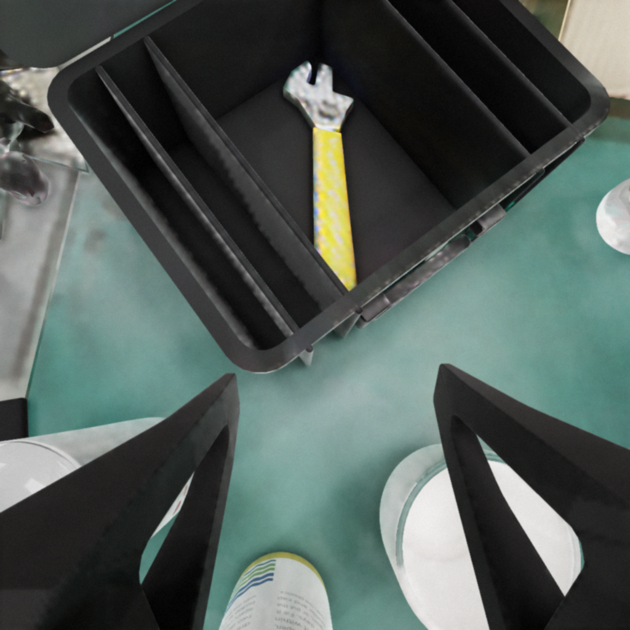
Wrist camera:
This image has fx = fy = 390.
Depth to the surface at <506, 562>, please.
1) 8.4 cm 2) 3.9 cm
Answer: 1
From the camera, how far is the dark knob at <25, 191>?
1) 30.3 cm 2) 17.7 cm 3) 6.1 cm 4) 10.4 cm
Answer: 1
From where the camera stands, is the surface at <109, 79> or the yellow adjustable wrench at <326, 203> closer?
1) the surface at <109, 79> 2) the yellow adjustable wrench at <326, 203>
Answer: 1
Looking at this photo, what's the depth of the surface at <401, 145>?
1) 15.4 cm 2) 32.0 cm
Answer: 2
Could you tell me how far apart the dark knob at <25, 191> and the yellow adjustable wrench at <326, 203> really are?
1) 23.3 cm 2) 64.0 cm 3) 38.6 cm 4) 106.2 cm
Answer: 1
Compute the depth of the surface at <280, 249> in camera coordinates.
1) 28.1 cm 2) 17.5 cm
Answer: 1
How far from the camera would you say the surface at <67, 133> is?
1) 9.7 cm 2) 6.4 cm 3) 14.6 cm 4) 22.0 cm
Answer: 4
